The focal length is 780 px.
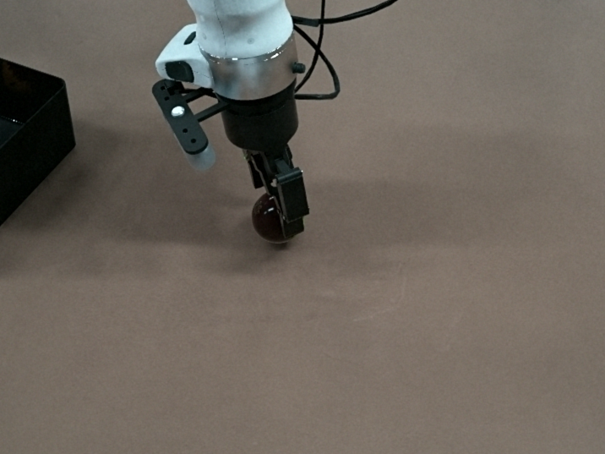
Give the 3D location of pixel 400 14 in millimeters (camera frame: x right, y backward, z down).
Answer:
(156, -1219, -337)

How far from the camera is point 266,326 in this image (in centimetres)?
83.3

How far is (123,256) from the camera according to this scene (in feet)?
2.90

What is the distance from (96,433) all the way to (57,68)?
548 millimetres

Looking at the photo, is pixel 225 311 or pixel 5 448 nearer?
pixel 5 448

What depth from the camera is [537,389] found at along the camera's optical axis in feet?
2.61

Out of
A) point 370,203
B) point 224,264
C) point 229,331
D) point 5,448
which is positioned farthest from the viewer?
point 370,203

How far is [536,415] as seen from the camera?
776 millimetres

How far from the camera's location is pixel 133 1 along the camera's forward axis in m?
1.20

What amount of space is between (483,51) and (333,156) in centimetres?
33.9

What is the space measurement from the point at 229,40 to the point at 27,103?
406 mm

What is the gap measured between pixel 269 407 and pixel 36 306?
0.27 m

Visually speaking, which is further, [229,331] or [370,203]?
[370,203]

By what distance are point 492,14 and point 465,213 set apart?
0.45 meters

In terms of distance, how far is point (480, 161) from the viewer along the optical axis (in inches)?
39.82

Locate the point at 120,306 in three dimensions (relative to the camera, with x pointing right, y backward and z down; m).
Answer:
(-0.189, -0.842, 0.083)

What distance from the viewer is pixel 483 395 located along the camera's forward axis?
0.79 meters

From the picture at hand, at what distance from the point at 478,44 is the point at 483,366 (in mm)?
571

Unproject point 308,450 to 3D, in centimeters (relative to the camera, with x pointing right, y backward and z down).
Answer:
(0.7, -74.6, 21.0)

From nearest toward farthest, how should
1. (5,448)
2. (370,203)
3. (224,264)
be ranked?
(5,448)
(224,264)
(370,203)

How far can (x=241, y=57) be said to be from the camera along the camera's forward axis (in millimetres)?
684

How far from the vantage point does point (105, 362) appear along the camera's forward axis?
0.80 meters
